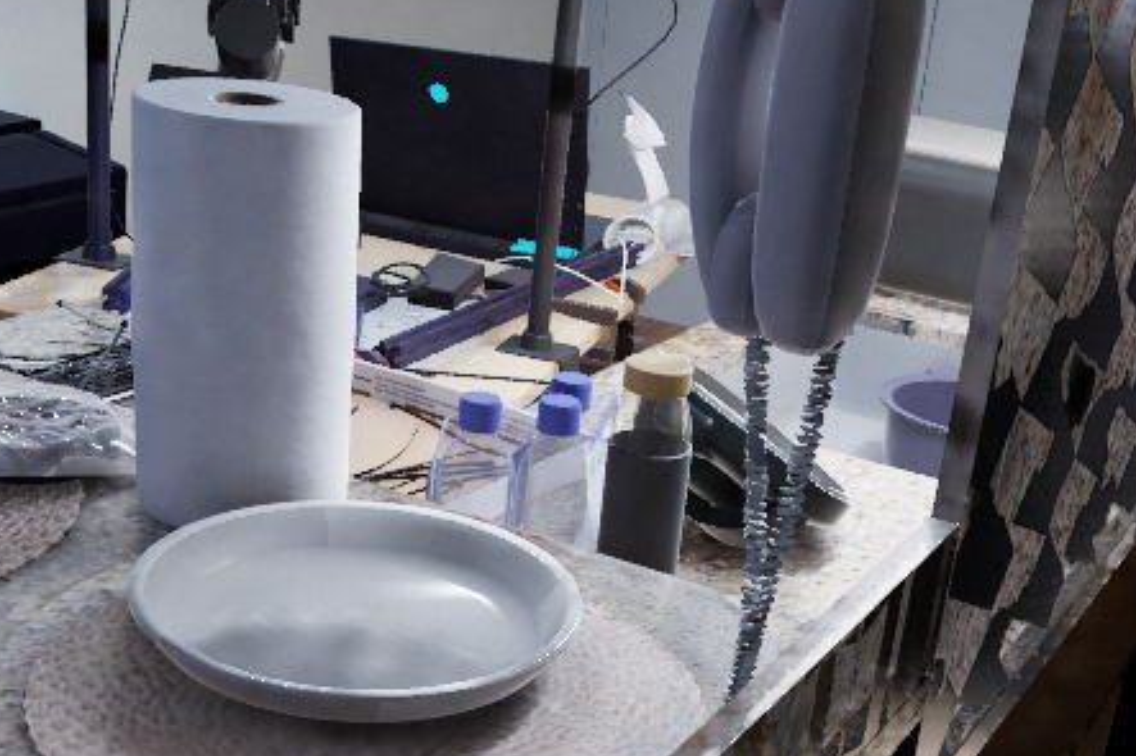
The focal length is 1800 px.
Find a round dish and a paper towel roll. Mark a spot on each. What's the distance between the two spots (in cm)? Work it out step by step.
Round dish: pixel (370, 649), depth ~ 109.2 cm
Paper towel roll: pixel (219, 252), depth ~ 115.2 cm
Offset in the image plane ~ 27.4 cm
Depth offset = 115.2 - 109.2 = 6.0 cm
Total distance = sqrt(offset in the image plane**2 + depth offset**2) = sqrt(27.4**2 + 6.0**2) = 28.0 cm
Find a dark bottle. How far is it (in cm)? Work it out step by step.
Position in the image: (647, 457)
Opposite edges: (605, 476), (687, 486)
Apparent size = sqrt((687 - 605)**2 + (486 - 476)**2) = 83 px
Real size ~ 6.2 cm
Depth = focal length * real size / apparent size = 1800 * 6.2 / 83 = 134.5 cm
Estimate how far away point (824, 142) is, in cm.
74.4
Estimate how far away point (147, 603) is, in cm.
105.3
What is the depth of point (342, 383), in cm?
124.0
